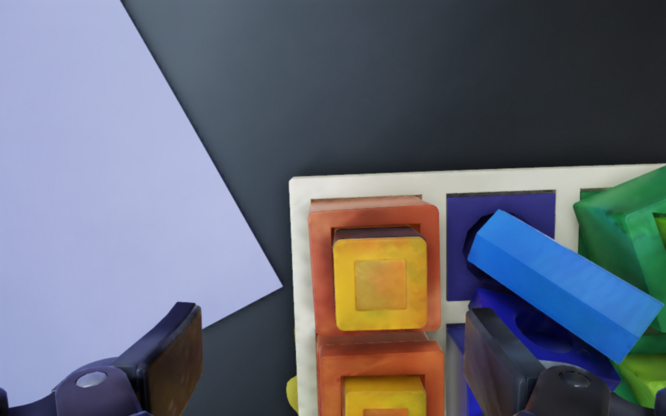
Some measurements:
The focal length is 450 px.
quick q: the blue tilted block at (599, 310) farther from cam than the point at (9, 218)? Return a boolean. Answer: False
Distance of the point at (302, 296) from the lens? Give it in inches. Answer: Approximately 9.0 inches.
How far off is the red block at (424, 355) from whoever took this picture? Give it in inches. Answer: Approximately 7.8 inches.
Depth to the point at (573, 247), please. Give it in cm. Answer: Approximately 23.0 centimeters.
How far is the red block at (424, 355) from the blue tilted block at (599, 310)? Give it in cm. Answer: Approximately 7.3 centimeters.
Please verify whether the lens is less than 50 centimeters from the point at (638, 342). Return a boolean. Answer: True
